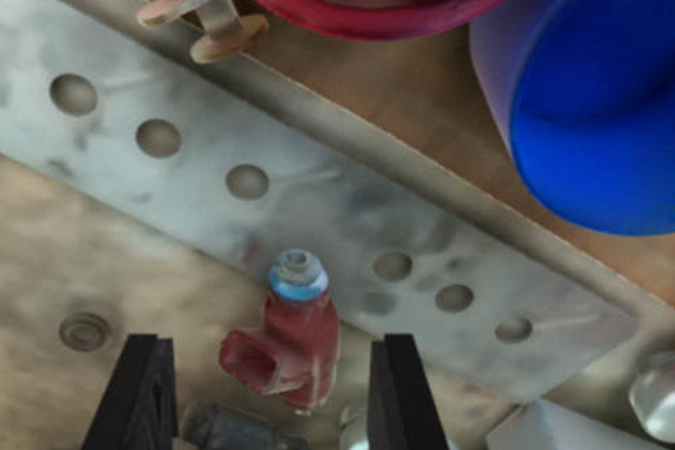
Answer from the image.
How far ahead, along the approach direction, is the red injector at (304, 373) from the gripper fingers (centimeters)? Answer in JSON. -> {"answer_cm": 0.6}
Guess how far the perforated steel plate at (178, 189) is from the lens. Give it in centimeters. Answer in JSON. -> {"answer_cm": 16.3}
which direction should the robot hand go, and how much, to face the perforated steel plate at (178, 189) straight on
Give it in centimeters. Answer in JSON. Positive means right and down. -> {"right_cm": -2.2, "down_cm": -4.1}
